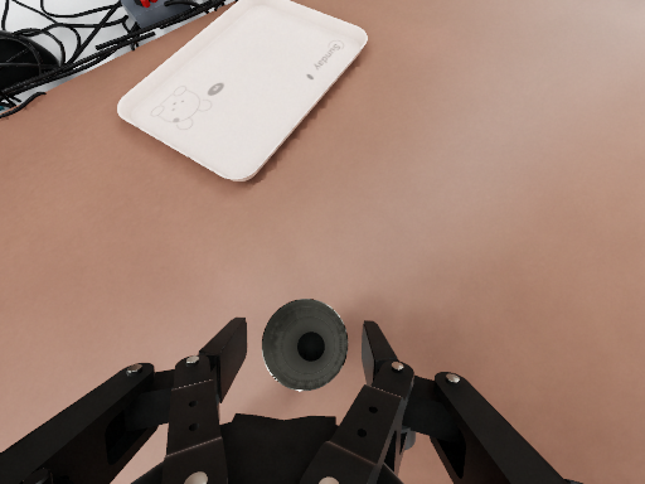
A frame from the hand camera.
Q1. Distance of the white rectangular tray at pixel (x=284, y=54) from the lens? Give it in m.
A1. 0.398

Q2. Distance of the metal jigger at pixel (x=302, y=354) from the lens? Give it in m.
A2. 0.191

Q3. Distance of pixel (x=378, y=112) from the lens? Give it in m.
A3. 0.359

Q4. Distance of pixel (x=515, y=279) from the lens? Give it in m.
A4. 0.275

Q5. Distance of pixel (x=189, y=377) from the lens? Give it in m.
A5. 0.097

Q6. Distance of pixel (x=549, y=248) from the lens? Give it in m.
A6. 0.286

